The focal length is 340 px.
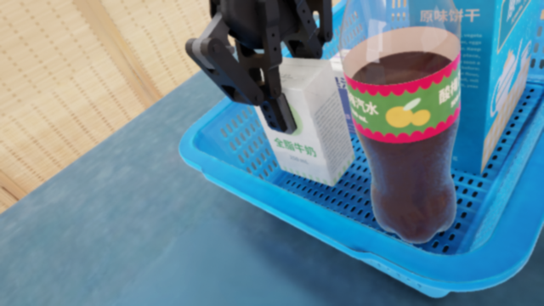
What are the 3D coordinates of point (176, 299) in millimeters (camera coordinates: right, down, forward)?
(-89, 137, 312)

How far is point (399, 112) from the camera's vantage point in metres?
0.18

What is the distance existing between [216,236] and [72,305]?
0.16 metres

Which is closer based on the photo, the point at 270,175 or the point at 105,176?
the point at 270,175

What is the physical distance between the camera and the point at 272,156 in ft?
1.21

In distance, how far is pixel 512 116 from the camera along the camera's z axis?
0.33 meters

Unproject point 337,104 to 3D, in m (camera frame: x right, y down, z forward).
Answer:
(0.054, -0.040, 0.277)

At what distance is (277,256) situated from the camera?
31.1 centimetres

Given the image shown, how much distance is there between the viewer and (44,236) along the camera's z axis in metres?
0.45

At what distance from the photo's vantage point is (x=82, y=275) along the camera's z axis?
375 millimetres

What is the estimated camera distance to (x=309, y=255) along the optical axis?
0.30m

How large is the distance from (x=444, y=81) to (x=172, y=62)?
1103mm

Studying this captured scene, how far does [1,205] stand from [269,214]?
42.23 inches

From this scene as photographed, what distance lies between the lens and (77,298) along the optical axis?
1.156 feet

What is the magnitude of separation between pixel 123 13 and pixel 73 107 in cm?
33.0

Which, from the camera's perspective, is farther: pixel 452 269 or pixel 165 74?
pixel 165 74

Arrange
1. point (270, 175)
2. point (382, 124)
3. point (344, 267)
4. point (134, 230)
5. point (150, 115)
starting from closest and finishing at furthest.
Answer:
point (382, 124), point (344, 267), point (270, 175), point (134, 230), point (150, 115)
